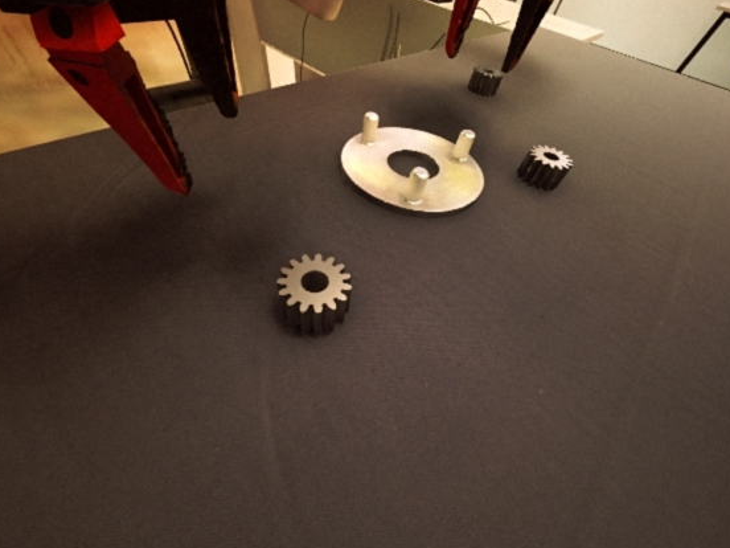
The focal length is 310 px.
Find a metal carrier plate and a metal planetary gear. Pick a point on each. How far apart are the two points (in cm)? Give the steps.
Metal carrier plate: pixel (442, 197), depth: about 26.4 cm
Metal planetary gear: pixel (556, 167), depth: about 29.0 cm
Gap in the image plane: about 12.0 cm
Depth gap = 29.0 - 26.4 = 2.6 cm
Distance = sqrt(gap in the image plane^2 + depth gap^2) = sqrt(12.0^2 + 2.6^2) = 12.3 cm
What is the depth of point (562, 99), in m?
0.469
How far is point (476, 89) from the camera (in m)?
0.438
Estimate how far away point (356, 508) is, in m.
0.132
